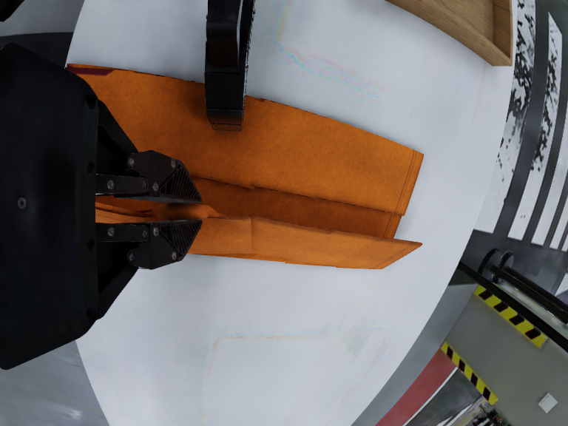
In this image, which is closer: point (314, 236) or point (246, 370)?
Point (314, 236).
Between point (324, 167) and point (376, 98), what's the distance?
~9.8 cm.
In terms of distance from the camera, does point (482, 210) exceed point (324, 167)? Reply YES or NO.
YES.
